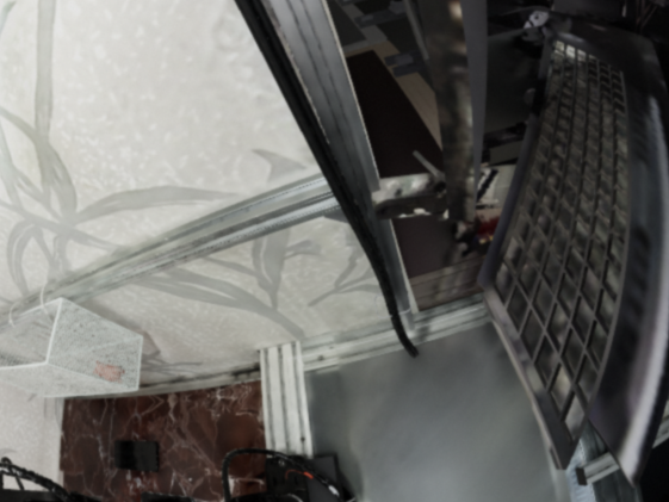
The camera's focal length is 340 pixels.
Question: camera to the white wire mesh basket at pixel <35, 375> distance pls
No need to be exact. Tell me briefly.
Answer: The depth of the white wire mesh basket at pixel <35, 375> is 0.36 m.

Question: How far is pixel <402, 359> to the white wire mesh basket at pixel <35, 375>? No need to be exact. Tell me briefly.
Answer: Straight-line distance, pixel <402, 359> to the white wire mesh basket at pixel <35, 375>: 0.63 m.

Question: Say the depth of pixel <334, 428>. No need to be exact. Tell me briefly.
Answer: Pixel <334, 428> sits 0.53 m from the camera.

Question: Can you tell me which is farther away, pixel <503, 408> or pixel <402, 359>? Tell me briefly.
Answer: Between pixel <503, 408> and pixel <402, 359>, the more distant from the lens is pixel <402, 359>.

Question: Depth of pixel <531, 448> from the viewer? No need to be exact. Tell me briefly.
Answer: The distance from the camera to pixel <531, 448> is 0.41 m.

